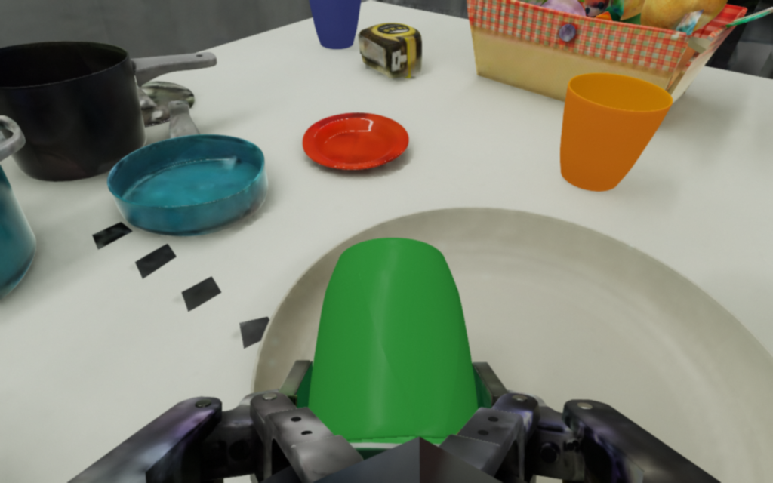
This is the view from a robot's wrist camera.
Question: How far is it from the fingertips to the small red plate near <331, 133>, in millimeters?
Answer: Around 312 millimeters

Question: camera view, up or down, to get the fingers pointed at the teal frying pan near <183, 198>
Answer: Up

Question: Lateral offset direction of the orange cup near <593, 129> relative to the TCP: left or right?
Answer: Right

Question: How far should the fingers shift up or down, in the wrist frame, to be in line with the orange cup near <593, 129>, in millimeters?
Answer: 138 millimeters up

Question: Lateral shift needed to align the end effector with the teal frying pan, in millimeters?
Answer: 165 millimeters to the left

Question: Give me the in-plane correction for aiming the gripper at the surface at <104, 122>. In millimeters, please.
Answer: 231 millimeters to the left; 147 millimeters up

